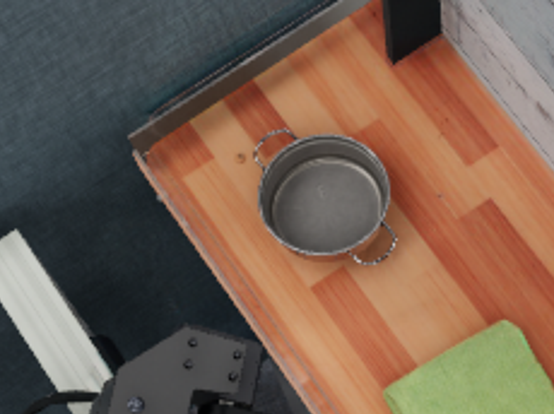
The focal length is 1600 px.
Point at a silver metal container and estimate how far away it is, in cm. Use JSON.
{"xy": [348, 208], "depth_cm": 121.9}
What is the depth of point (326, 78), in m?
1.26
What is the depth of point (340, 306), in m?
1.19
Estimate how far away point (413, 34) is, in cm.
123.6
